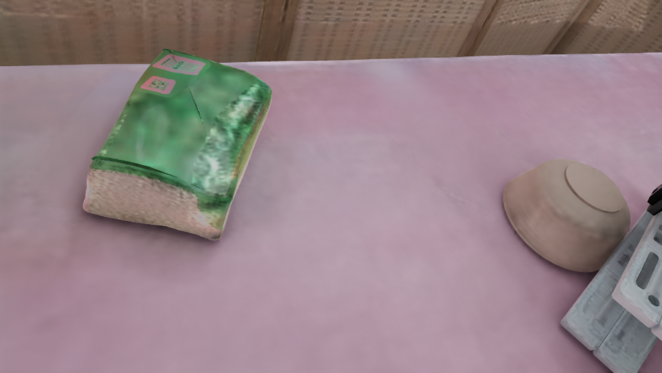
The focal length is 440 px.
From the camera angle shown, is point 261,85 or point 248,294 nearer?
point 248,294

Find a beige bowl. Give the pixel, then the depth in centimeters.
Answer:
(552,192), 38.8 centimeters

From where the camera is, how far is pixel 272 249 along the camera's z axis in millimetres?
331

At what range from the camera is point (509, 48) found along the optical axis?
119.5 cm

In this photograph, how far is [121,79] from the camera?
401 mm

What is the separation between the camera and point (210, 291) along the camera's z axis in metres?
0.30

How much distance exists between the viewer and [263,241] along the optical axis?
1.093 ft

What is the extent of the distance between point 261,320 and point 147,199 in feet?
0.36

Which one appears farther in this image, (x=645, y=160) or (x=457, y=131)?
(x=645, y=160)

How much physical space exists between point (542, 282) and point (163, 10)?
637mm

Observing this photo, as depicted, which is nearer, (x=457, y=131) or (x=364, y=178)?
(x=364, y=178)

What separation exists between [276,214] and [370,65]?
0.855 ft

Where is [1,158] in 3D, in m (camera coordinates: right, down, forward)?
(-0.239, -0.020, 0.318)

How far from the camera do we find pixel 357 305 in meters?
0.32

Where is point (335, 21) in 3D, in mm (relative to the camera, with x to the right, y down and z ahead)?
(8, -306, 812)

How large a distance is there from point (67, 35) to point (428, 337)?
2.167 feet

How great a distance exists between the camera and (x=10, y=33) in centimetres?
62.2

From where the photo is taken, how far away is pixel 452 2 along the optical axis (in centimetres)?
89.4
